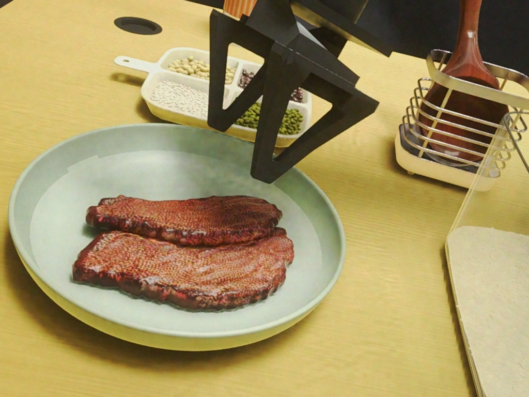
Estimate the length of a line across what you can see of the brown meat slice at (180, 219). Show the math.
True size ≈ 12.8 cm
Opposite edges: (85, 219), (279, 220)
Apparent size = √((279 − 85)² + (220 − 219)²) = 194 px
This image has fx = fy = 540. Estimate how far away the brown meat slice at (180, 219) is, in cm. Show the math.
Distance = focal length × true size ÷ apparent size = 540 × 12.8 ÷ 194 = 35.6 cm
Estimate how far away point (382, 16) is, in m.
1.159
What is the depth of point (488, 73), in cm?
49.3
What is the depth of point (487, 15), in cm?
115.5
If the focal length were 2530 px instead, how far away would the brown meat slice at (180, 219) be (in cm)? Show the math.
Distance = focal length × true size ÷ apparent size = 2530 × 12.8 ÷ 194 = 166.9 cm
